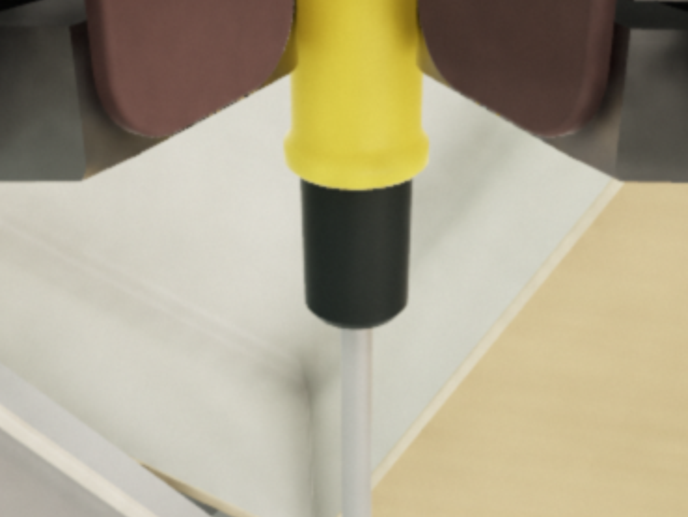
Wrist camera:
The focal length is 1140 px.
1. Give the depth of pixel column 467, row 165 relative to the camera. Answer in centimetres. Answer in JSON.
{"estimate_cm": 27.0}
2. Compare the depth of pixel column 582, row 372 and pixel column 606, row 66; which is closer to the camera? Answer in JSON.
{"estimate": "pixel column 606, row 66"}
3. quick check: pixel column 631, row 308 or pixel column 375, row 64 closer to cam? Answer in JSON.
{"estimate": "pixel column 375, row 64"}
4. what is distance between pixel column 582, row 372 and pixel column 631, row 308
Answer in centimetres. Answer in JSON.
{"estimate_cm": 2.4}
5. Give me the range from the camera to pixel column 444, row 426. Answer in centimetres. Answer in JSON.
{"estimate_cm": 32.5}
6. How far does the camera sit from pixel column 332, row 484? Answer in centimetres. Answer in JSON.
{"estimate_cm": 25.7}
